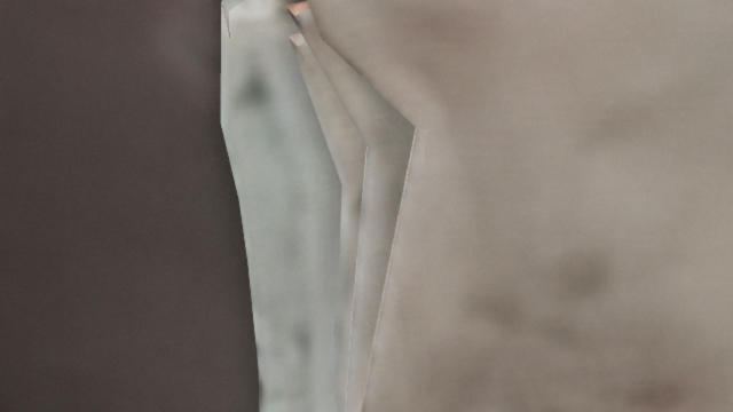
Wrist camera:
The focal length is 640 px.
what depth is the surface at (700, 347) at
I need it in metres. 0.136 metres
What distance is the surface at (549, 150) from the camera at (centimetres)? 11.6 centimetres
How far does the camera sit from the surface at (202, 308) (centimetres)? 17.5 centimetres
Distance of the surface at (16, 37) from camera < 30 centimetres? Yes
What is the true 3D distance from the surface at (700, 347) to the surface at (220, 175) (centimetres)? 11.4 centimetres
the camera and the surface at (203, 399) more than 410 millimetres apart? No
